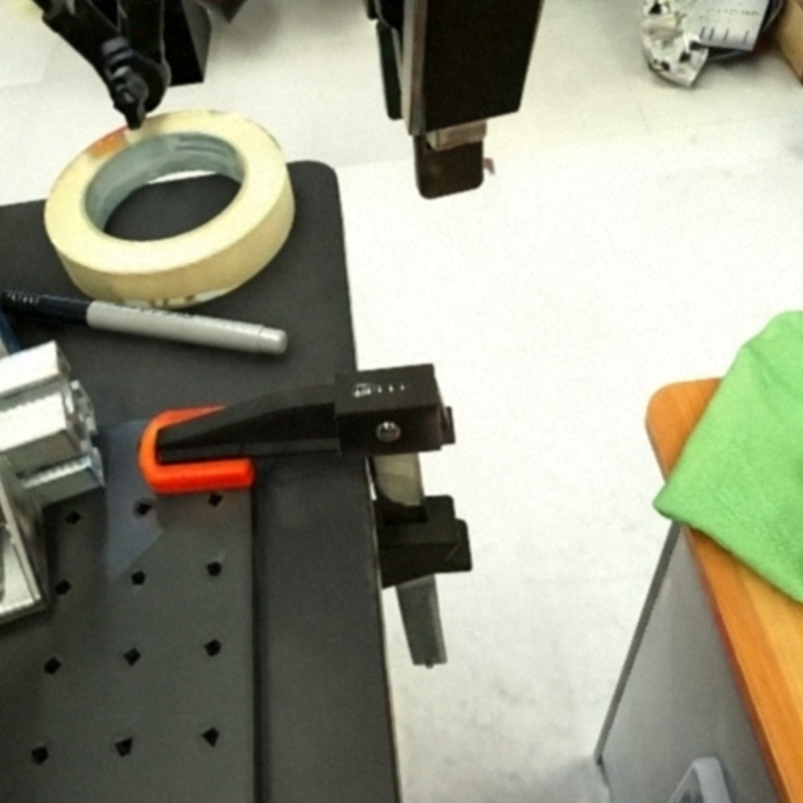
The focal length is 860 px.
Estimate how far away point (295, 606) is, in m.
0.280
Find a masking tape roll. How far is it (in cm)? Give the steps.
Position in the image: (113, 177)
Edges: (56, 249), (288, 172)
Apparent size = sqrt((288 - 56)**2 + (249 - 172)**2) = 244 px
True size ~ 10.8 cm
Distance from the camera = focal length * true size / apparent size = 860 * 10.8 / 244 = 38.1 cm
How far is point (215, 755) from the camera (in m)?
0.243
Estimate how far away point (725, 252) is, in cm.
129.9
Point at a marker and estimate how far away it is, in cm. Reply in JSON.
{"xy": [212, 335], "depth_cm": 35.0}
